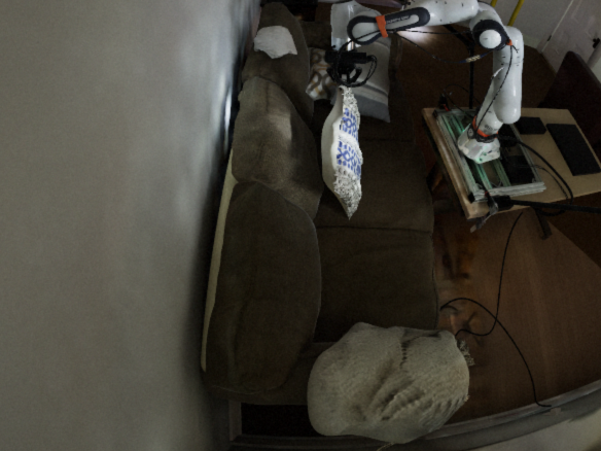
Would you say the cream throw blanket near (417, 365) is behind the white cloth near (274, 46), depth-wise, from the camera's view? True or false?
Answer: false
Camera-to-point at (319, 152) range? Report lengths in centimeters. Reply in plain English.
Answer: The distance from the camera to the point at (319, 152) is 166.2 cm.
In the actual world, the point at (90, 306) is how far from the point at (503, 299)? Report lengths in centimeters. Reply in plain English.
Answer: The vector from the point at (90, 306) to the point at (503, 299) has a length of 215.5 cm.
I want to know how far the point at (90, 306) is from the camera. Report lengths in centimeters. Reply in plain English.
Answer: The depth of the point at (90, 306) is 44.6 cm.
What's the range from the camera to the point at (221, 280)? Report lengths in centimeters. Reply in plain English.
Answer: The point at (221, 280) lies at roughly 97.3 cm from the camera.
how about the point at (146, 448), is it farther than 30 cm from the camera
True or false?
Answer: true
